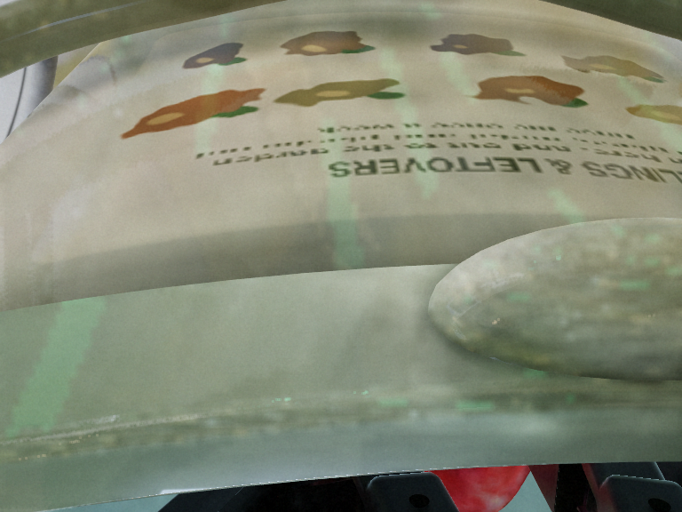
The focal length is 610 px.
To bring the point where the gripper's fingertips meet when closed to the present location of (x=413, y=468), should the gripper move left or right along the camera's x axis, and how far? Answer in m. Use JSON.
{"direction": "left", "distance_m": 0.024}

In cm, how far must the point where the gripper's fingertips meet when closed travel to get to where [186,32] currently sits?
12.4

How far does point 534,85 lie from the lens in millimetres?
133

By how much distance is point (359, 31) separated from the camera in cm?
15.8

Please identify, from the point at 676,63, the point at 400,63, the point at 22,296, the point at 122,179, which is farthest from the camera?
the point at 676,63

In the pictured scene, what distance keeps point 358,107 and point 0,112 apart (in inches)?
5.08

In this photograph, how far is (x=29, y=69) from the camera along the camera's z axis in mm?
168

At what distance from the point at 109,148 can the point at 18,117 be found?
79 millimetres

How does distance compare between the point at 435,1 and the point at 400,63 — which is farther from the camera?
the point at 435,1

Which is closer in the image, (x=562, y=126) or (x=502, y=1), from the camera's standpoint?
(x=562, y=126)

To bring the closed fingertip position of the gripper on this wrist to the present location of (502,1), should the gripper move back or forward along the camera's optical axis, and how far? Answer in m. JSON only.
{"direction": "forward", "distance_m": 0.020}

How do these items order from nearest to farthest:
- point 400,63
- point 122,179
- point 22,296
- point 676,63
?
point 22,296
point 122,179
point 400,63
point 676,63

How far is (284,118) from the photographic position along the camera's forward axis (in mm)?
118

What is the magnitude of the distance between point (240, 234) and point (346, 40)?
8.3 cm

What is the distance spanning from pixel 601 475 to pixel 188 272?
0.258ft

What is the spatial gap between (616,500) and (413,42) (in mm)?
110

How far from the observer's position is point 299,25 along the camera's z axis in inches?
6.46

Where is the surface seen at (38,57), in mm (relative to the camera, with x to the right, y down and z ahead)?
(-73, -48, 147)

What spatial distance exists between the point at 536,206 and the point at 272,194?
0.040 m

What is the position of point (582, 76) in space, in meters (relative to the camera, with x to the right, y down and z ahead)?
(0.056, -0.042, 0.142)

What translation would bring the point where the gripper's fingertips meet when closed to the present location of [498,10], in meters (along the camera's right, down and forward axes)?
(0.016, -0.109, 0.012)

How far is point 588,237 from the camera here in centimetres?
5.3

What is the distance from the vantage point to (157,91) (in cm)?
13.9

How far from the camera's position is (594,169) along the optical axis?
103 mm

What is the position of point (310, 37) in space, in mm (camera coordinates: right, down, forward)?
(-8, -55, 156)

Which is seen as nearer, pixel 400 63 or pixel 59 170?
pixel 59 170

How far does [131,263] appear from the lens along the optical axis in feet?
0.285
